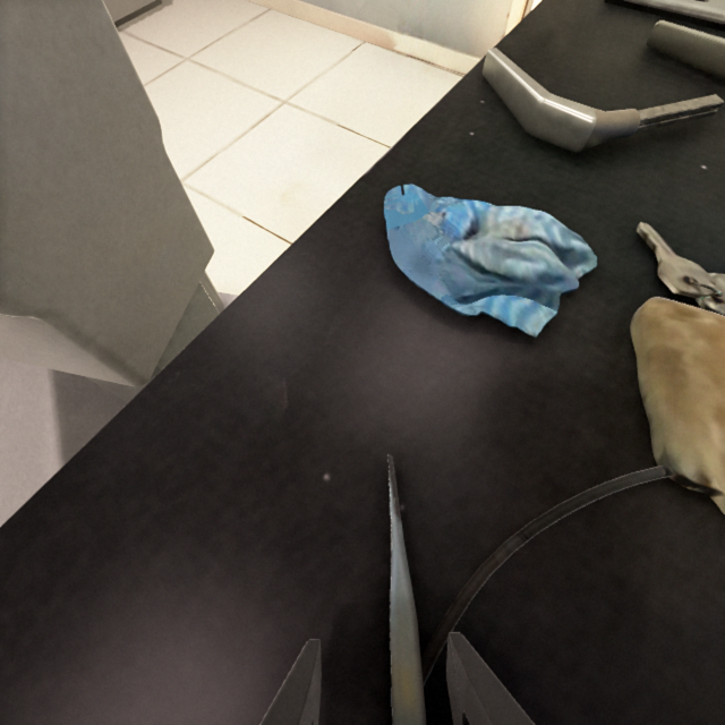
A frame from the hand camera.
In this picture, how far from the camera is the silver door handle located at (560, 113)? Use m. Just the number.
0.191
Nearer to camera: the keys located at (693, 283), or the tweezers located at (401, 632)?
tweezers
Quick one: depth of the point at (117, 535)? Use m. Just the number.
0.121
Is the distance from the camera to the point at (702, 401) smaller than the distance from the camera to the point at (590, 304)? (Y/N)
Y
